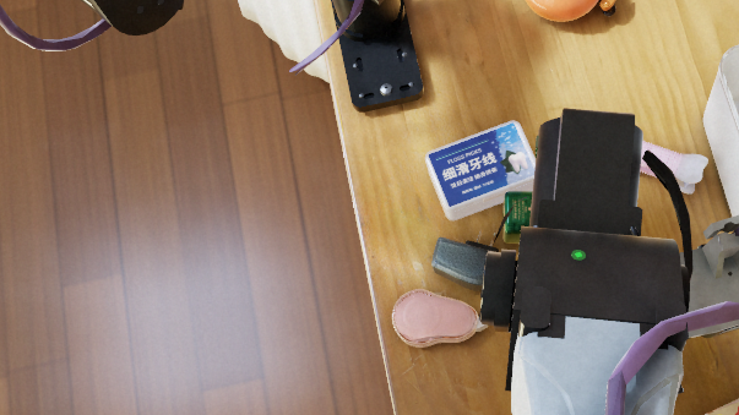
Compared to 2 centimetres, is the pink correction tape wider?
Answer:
Yes
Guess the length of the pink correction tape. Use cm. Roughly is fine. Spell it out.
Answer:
Seven centimetres
